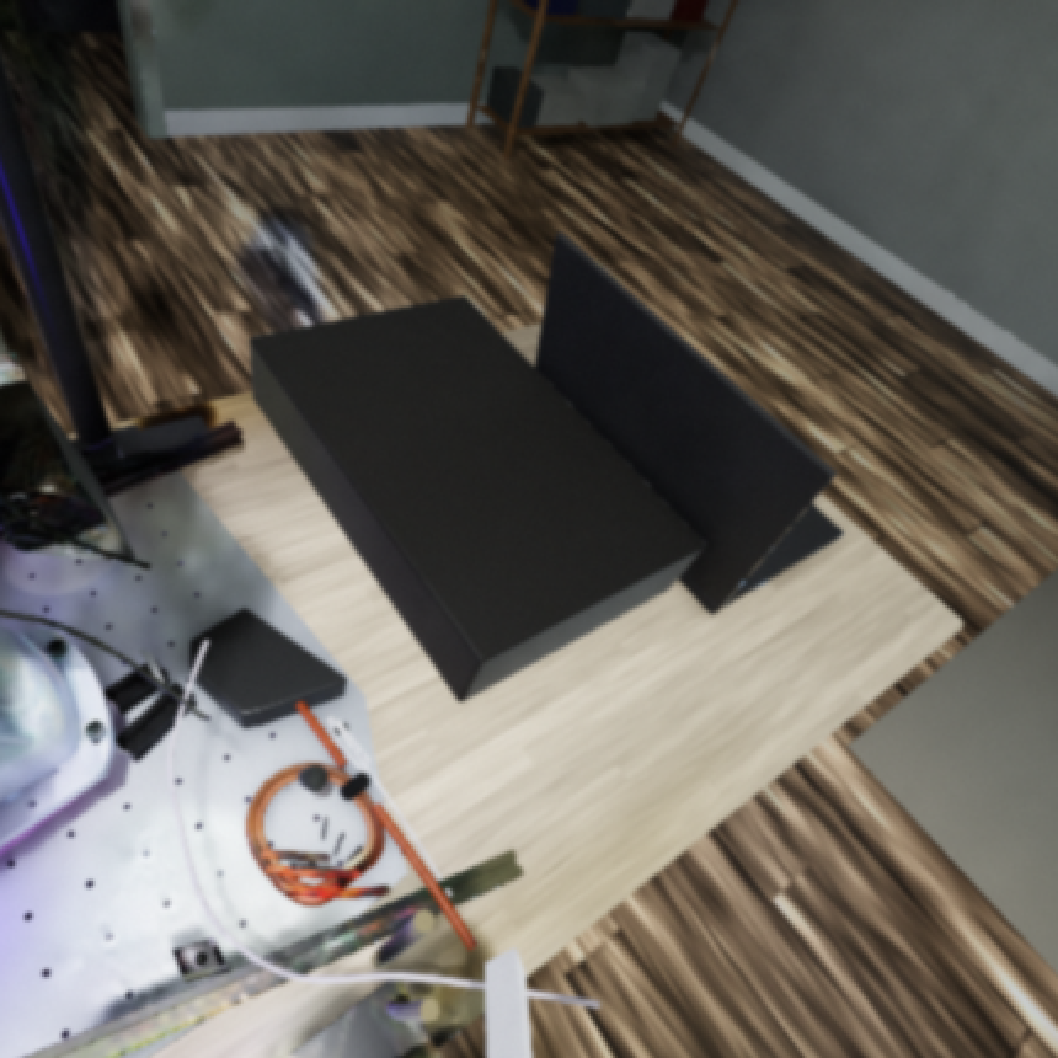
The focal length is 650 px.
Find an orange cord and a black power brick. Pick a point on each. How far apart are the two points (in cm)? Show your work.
Orange cord: pixel (294, 889), depth ≈ 47.2 cm
Black power brick: pixel (271, 668), depth ≈ 55.2 cm
Difference across the image ≈ 15.6 cm
Depth difference = 55.2 - 47.2 = 8.0 cm
Straight-line distance = sqrt(difference across the image^2 + depth difference^2) = sqrt(15.6^2 + 8.0^2) = 17.5 cm
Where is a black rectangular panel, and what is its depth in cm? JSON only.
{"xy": [655, 370], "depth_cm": 62.6}
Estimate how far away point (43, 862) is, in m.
0.467
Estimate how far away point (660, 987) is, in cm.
118.6
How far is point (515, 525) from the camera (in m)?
0.640
